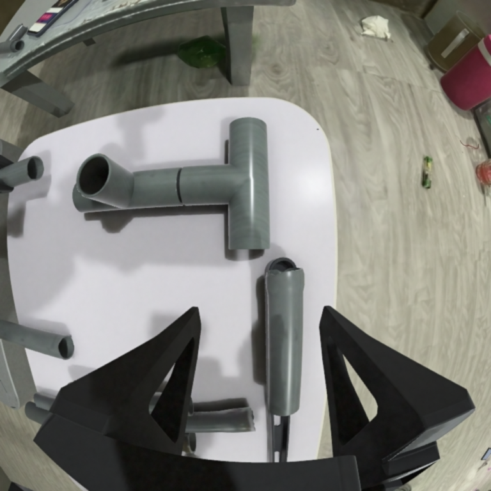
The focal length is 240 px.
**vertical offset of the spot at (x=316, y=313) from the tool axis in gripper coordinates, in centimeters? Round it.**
Move 6cm down.

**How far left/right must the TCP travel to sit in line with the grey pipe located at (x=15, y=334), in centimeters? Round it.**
Maybe 28cm left.

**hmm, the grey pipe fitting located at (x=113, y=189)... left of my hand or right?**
Left, I think.

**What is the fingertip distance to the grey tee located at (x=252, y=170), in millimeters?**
106mm in a straight line.

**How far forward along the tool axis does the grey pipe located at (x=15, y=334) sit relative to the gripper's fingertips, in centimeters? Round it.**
2cm or so.

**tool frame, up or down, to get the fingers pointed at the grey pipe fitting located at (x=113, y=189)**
It's up in the gripper's frame.

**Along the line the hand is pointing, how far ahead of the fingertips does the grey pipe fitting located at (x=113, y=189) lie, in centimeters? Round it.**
That'd be 6cm.

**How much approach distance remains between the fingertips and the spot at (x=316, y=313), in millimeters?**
Approx. 68mm.

